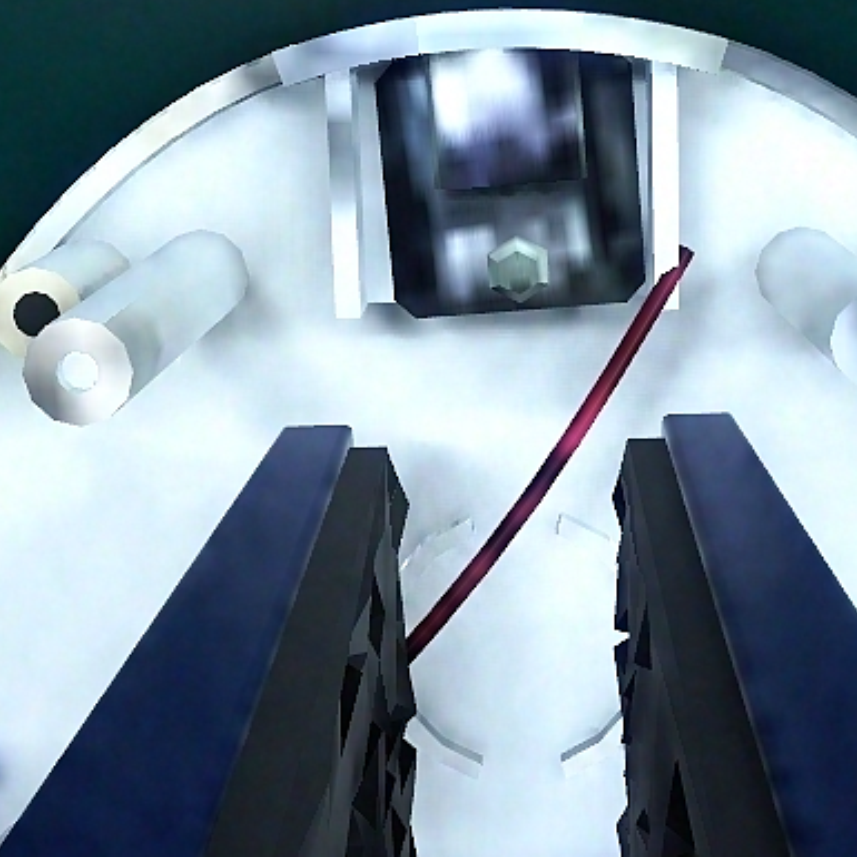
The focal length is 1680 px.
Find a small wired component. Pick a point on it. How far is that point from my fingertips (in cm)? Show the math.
Where the fingertips would meet: pixel (514, 661), depth ~ 9.1 cm
Small wired component: pixel (481, 134), depth ~ 9.5 cm
Forward = object depth - fingertip depth = 9.5 - 9.1 = 0.4 cm
Right of the fingertips ~ -0.2 cm
Down from the fingertips ~ -2.9 cm
Distance = sqrt(forward**2 + right**2 + down**2) = sqrt(0.4**2 + (-0.2)**2 + (-2.9)**2) = 2.9 cm
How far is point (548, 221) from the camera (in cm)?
9.9
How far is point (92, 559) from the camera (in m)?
0.113
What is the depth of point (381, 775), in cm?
7.6
